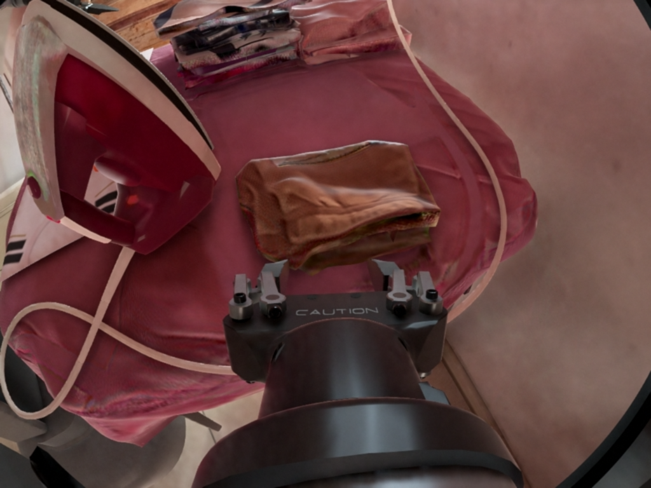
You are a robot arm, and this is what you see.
Question: For the folded white garment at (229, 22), what's the left/right correction for the gripper?
a) 5.3 inches to the right
b) 5.3 inches to the left
Answer: b

Question: The gripper should point straight at point (497, 191). How far must it move in each in-plane direction?
a) 6.9 inches to the right; 2.2 inches up
b) 6.9 inches to the left; 2.2 inches up
c) 6.9 inches to the right; 2.2 inches down
d) 6.9 inches to the left; 2.2 inches down
Answer: a

Question: where's the folded brown shorts at (356, 207) from the tool tip, lateral vertical and depth
a) 0.9 inches to the right; 1.6 inches up; 0.8 inches forward
b) 0.9 inches to the left; 1.6 inches down; 0.8 inches forward
c) 0.9 inches to the right; 1.6 inches down; 0.8 inches forward
d) 0.9 inches to the left; 1.6 inches up; 0.8 inches forward
Answer: a

Question: How far past the fingertips, in the pointing direction, is the folded white garment?
a) 3.8 inches
b) 7.5 inches
c) 14.9 inches
d) 1.9 inches
Answer: b

Question: How far should you strafe to line up with the folded clothes at (178, 44)?
a) 8.2 inches to the right
b) 8.2 inches to the left
Answer: b

Question: Would the gripper have to move left or right to meet point (314, 199)?
a) left
b) right
Answer: a

